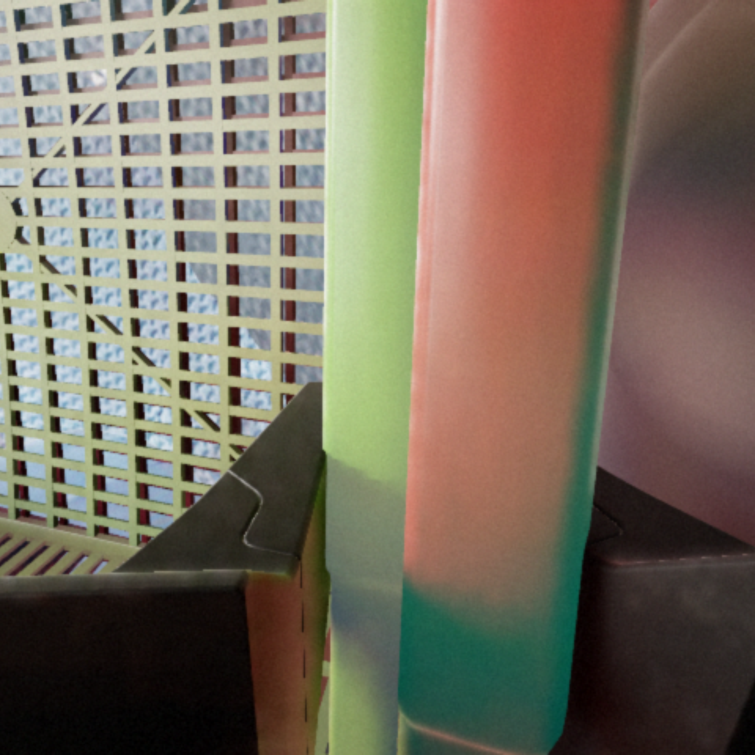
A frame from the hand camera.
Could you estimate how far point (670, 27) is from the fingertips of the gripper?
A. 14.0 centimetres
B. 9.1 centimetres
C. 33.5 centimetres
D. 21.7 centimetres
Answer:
D.
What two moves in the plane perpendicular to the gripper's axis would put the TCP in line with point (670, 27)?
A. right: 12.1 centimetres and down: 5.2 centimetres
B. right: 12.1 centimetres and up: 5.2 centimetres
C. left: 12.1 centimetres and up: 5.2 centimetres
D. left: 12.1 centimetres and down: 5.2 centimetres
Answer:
B.
